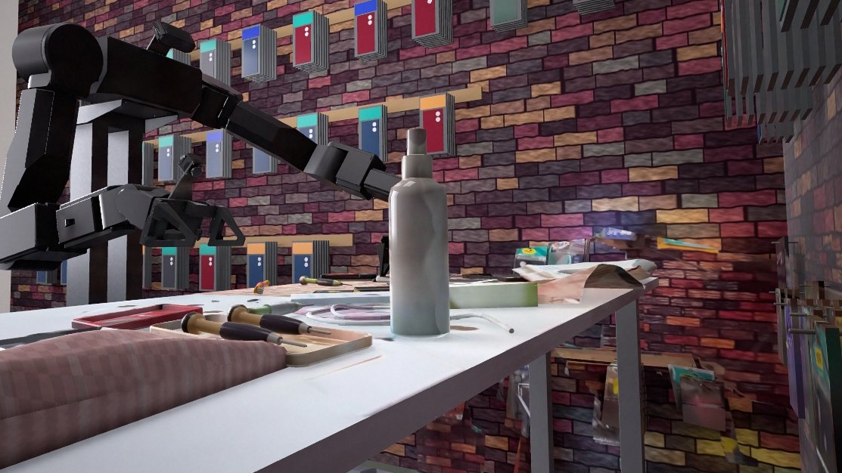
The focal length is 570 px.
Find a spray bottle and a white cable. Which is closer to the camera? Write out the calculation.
Spray bottle: at (415, 295), depth: about 44.9 cm
White cable: at (319, 319), depth: about 54.6 cm
Depths: 44.9 < 54.6
Answer: spray bottle
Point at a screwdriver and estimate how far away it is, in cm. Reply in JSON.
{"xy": [265, 323], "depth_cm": 46.0}
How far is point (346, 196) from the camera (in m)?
2.242
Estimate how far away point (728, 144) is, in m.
1.585
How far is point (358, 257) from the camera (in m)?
2.198
